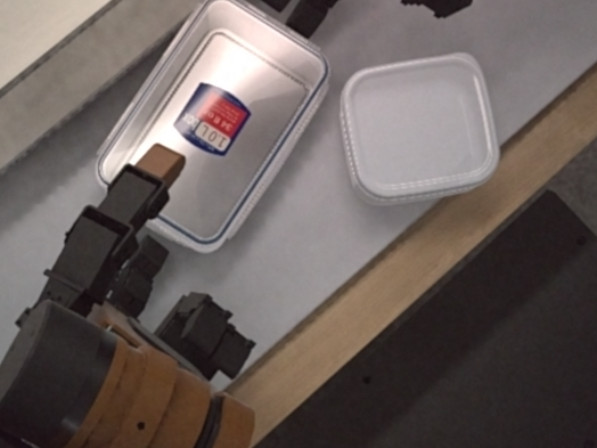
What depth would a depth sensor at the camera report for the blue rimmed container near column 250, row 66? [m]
around 1.4 m
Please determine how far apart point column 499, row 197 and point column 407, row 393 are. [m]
around 0.3 m
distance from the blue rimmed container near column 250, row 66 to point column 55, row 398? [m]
around 0.5 m
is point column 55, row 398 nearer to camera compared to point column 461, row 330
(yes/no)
yes
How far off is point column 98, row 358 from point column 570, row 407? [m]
around 0.8 m
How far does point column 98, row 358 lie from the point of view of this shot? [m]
around 1.0 m
